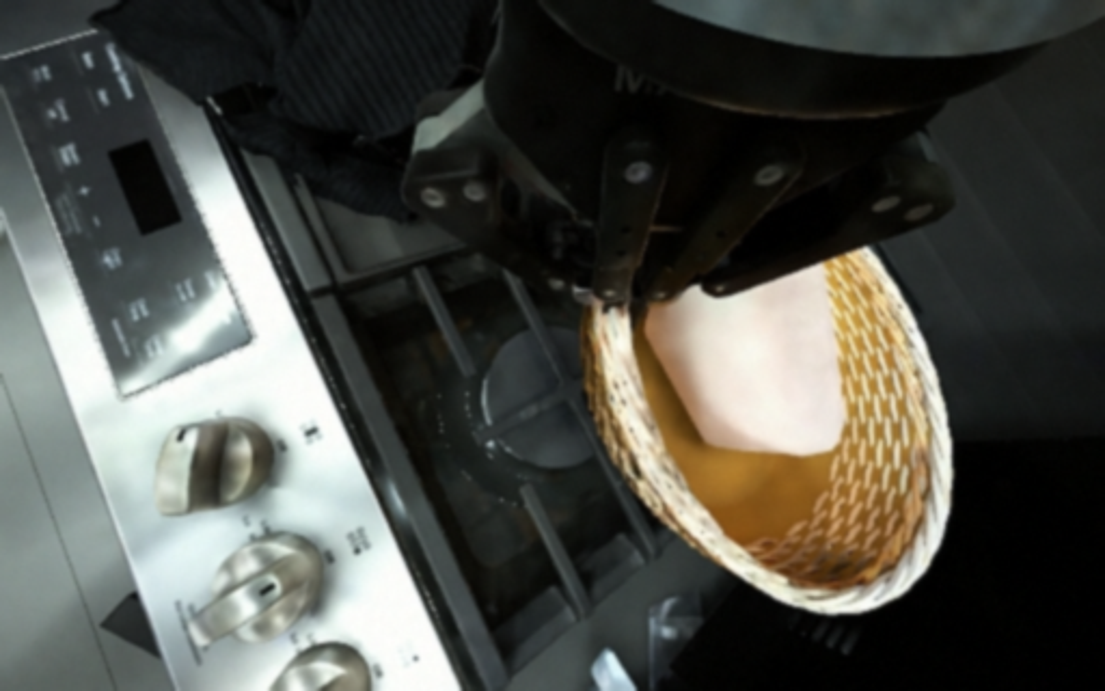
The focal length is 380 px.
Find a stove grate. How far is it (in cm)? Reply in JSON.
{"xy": [419, 286], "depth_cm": 25.5}
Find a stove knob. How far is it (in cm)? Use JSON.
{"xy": [206, 450], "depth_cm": 19.7}
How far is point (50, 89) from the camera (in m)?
0.25
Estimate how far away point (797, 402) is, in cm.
17.1
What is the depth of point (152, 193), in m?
0.24
